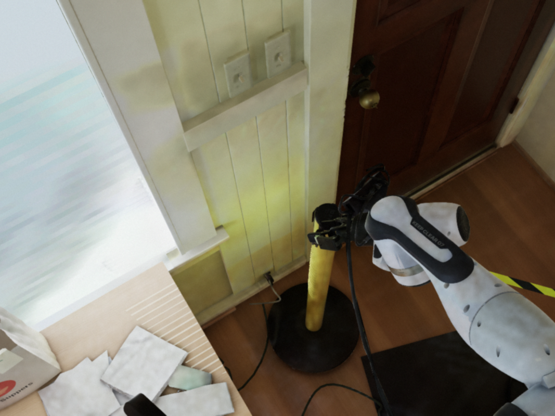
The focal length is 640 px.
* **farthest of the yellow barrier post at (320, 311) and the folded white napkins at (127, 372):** The yellow barrier post.
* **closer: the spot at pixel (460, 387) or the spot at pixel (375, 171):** The spot at pixel (375, 171).
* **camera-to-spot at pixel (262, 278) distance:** 2.46 metres.
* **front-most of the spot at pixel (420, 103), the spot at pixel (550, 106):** The spot at pixel (420, 103).
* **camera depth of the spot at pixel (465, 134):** 2.47 metres.
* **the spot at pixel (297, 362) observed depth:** 2.36 metres.
